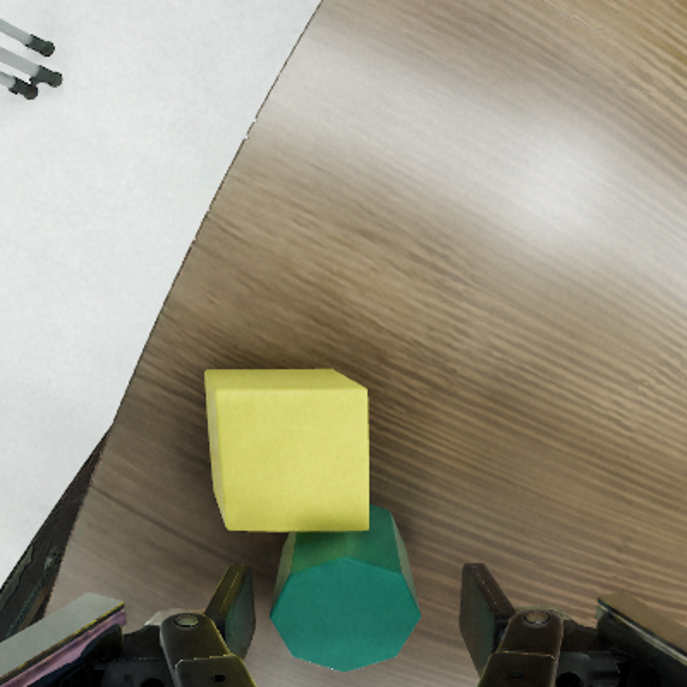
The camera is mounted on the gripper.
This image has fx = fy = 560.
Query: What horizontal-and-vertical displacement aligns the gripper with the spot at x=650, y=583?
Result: Right: 11.3cm, down: 2.3cm
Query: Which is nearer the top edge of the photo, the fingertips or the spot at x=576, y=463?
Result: The spot at x=576, y=463
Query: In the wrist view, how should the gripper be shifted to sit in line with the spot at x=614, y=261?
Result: Right: 8.3cm, up: 9.7cm
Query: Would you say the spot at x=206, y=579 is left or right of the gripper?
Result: Left
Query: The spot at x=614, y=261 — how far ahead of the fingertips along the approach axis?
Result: About 0.9cm
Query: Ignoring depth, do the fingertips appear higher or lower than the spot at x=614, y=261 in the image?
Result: Lower
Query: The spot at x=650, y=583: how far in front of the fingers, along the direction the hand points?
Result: About 2.9cm
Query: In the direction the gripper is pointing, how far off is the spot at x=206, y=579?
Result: About 2.5cm
